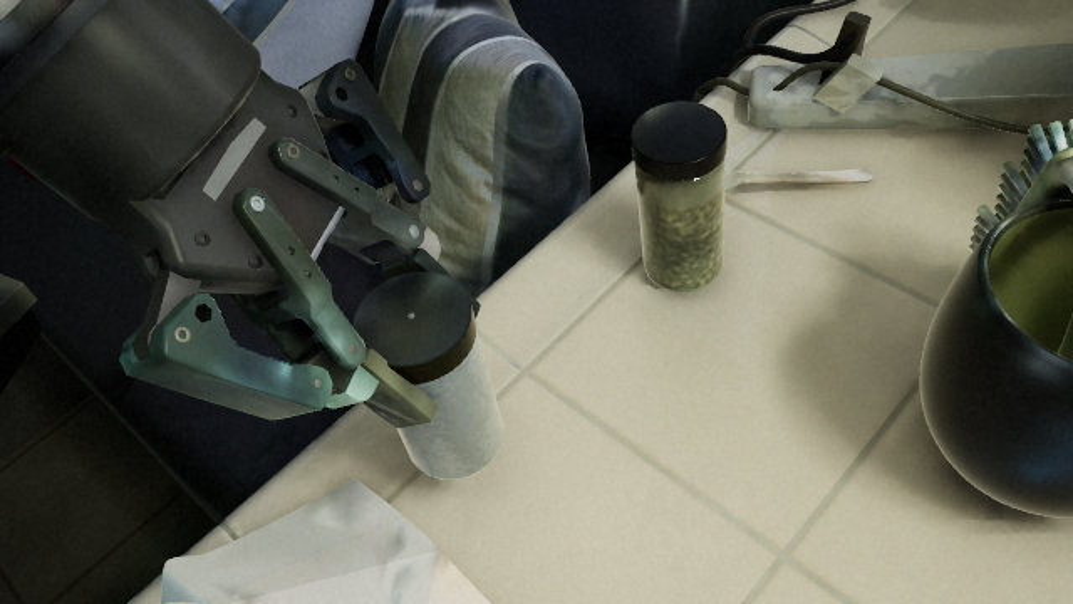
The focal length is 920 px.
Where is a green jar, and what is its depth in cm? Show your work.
Position in the image: (673, 217)
Edges: (640, 229), (724, 224)
Apparent size = √((724 - 640)² + (229 - 224)²) = 84 px
Physical size ≈ 4.1 cm
Depth = focal length × physical size / apparent size = 920 × 4.1 / 84 = 44.9 cm
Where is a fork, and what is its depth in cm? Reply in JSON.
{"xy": [740, 178], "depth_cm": 50.9}
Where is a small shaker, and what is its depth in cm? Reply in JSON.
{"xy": [446, 453], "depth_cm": 36.9}
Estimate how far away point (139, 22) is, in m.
0.249
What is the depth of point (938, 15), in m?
0.599
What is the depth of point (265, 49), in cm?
122.8
